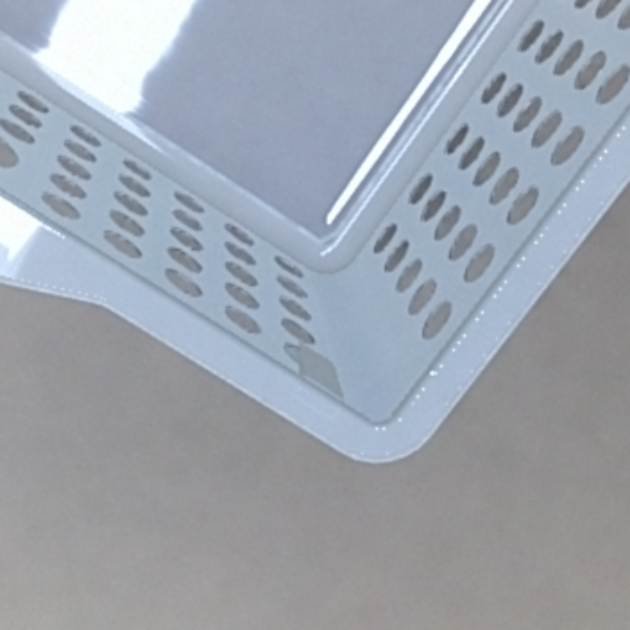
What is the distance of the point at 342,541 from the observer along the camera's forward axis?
0.33 meters

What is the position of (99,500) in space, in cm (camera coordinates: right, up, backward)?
(-4.8, -4.1, -32.6)

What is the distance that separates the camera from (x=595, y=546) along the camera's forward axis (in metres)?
0.34

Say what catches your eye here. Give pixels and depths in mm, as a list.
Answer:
- white basket (287, 52): 298 mm

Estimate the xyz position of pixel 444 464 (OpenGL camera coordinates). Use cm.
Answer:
(2.8, -3.3, -33.1)

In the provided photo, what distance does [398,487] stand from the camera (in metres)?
0.33

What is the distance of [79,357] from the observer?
12.43 inches

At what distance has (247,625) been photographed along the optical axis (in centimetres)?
33.9

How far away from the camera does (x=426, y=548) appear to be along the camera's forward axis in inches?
13.26

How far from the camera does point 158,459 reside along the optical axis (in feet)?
1.06

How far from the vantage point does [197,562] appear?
1.092ft
